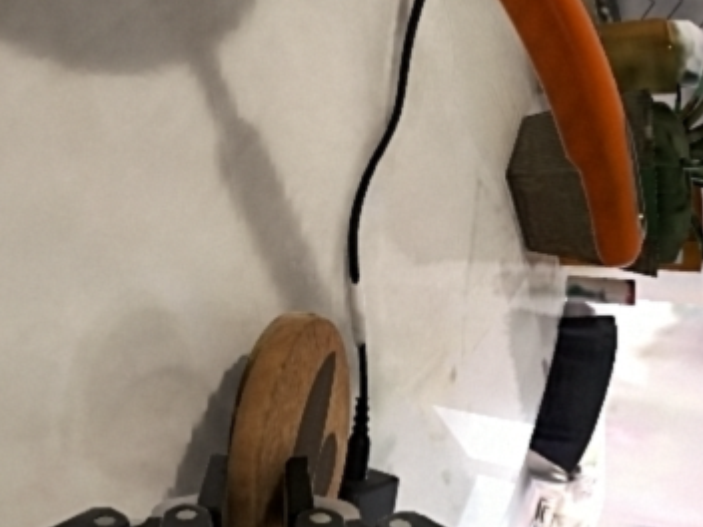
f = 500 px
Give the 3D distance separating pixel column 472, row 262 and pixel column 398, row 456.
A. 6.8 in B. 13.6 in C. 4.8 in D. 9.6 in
A
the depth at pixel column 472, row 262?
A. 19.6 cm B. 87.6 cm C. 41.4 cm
C
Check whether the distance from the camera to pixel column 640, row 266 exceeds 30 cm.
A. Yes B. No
A
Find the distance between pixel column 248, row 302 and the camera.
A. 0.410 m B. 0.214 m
B
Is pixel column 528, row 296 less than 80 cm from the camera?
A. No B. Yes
B
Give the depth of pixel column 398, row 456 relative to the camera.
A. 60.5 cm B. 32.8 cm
B
